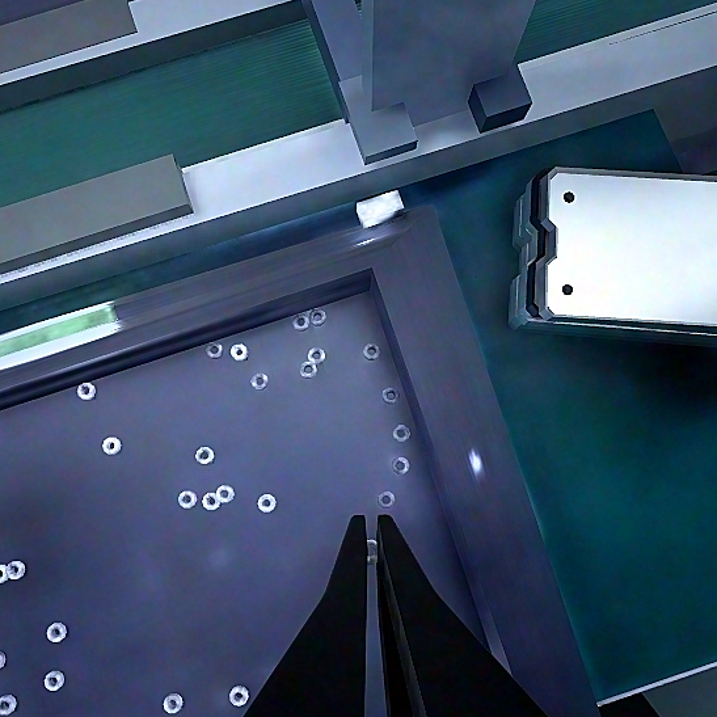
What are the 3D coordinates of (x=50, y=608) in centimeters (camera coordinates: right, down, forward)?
(-11.1, 9.0, 15.4)

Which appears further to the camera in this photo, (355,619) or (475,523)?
(475,523)

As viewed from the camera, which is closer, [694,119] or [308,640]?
[308,640]

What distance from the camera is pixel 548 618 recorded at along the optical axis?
0.492 feet

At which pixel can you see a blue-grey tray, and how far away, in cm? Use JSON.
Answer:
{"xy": [109, 547], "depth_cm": 15.9}

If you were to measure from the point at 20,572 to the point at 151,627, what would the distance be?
2.00 inches

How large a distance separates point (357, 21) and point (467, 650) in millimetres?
196

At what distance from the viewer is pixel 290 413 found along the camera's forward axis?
171mm

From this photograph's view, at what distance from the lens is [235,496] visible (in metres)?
0.16

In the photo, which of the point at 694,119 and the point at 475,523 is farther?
the point at 694,119

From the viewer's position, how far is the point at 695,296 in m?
0.16

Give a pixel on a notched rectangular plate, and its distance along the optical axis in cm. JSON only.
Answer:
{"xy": [536, 198], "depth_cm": 16.9}

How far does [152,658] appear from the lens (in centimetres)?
15.1

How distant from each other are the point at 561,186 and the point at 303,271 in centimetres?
9.2

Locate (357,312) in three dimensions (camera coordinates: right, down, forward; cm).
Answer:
(-0.1, -1.6, 18.0)

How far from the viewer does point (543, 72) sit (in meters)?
0.19

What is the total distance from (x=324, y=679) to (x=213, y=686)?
0.407 ft

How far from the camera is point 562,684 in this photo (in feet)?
0.48

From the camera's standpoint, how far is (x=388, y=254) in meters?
0.18
